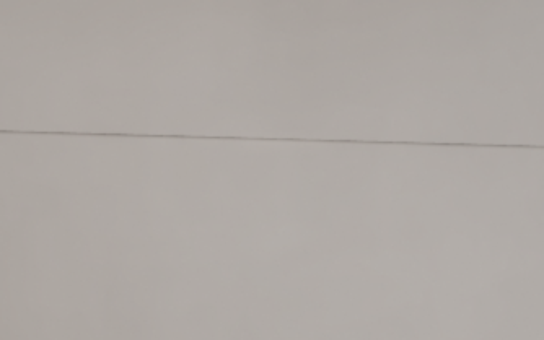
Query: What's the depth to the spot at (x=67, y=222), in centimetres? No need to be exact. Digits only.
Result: 41
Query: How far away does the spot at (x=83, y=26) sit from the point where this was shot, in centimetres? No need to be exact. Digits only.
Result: 37
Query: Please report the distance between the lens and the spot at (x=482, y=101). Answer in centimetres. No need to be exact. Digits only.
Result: 38
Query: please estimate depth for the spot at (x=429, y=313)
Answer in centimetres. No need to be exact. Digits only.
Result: 43
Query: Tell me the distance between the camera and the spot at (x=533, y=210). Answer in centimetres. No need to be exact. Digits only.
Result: 40
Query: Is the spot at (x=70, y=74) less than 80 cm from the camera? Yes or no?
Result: yes
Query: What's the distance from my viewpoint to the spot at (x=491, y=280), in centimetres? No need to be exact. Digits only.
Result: 42
